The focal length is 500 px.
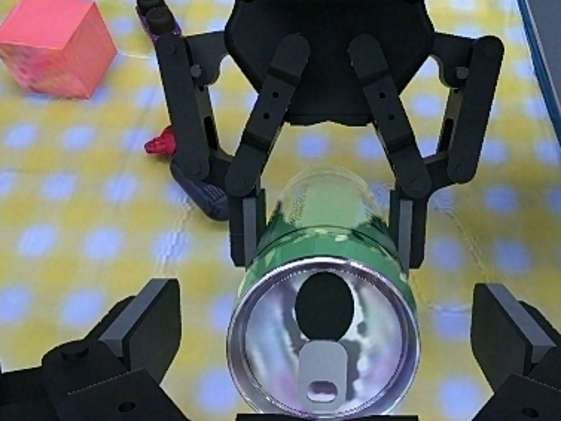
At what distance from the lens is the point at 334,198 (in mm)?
192

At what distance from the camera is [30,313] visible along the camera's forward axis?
0.399 m

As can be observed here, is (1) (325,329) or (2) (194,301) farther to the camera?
(2) (194,301)

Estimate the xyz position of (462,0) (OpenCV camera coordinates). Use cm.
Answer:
(21.3, -24.5, 55.3)

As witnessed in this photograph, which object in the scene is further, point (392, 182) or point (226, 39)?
point (392, 182)

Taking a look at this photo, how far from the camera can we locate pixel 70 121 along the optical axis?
495mm

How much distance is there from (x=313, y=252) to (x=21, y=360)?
32.1 centimetres

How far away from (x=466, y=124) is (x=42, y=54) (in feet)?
1.341

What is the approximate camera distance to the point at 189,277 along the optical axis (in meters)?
0.403

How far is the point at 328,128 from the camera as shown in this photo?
47.0 cm

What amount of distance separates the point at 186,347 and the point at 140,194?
0.470ft

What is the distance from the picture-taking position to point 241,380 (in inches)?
5.83

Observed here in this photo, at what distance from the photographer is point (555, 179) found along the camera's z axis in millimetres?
424

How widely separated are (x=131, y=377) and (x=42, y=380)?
0.029 meters

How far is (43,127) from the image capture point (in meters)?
0.493

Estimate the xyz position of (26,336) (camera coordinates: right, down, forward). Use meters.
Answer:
(-0.183, 0.090, 0.390)
